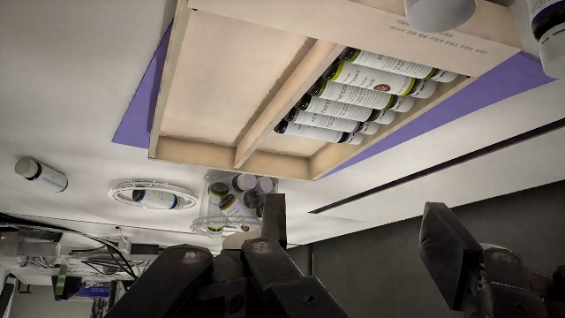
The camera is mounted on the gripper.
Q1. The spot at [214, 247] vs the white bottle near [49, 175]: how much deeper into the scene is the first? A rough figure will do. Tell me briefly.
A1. 67cm more distance.

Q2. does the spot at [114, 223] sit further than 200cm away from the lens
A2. no

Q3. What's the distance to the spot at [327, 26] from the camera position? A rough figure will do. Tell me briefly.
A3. 23cm from the camera.

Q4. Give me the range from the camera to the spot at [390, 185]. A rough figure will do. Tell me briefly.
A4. The camera is 61cm from the spot at [390, 185].

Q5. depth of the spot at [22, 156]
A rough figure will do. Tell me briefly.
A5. Somewhere near 54cm.

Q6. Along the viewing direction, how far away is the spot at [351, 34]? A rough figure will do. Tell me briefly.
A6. Its depth is about 24cm.

